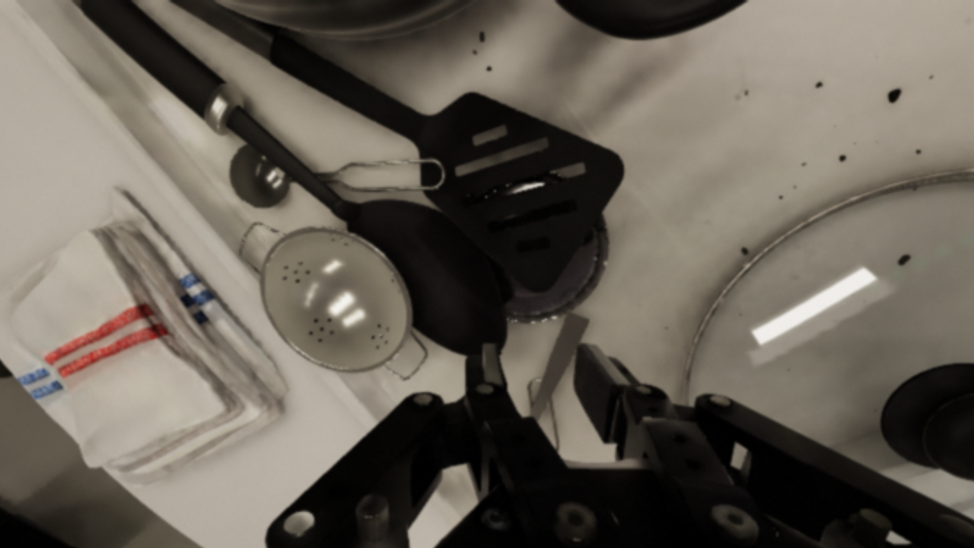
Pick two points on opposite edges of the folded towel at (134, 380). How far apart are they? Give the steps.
Actual size ≈ 17.3 cm
Edge pixels: (47, 274), (197, 456)
Apparent size = √((197 − 47)² + (456 − 274)²) = 236 px
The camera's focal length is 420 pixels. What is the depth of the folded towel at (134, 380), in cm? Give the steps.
Distance from the camera = focal length × actual size / apparent size = 420 × 17.3 / 236 = 30.8 cm
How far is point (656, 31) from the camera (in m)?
0.12
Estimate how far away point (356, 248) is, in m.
0.27
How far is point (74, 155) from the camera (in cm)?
29.2
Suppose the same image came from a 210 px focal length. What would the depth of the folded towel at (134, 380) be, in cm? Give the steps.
Distance from the camera = focal length × actual size / apparent size = 210 × 17.3 / 236 = 15.4 cm
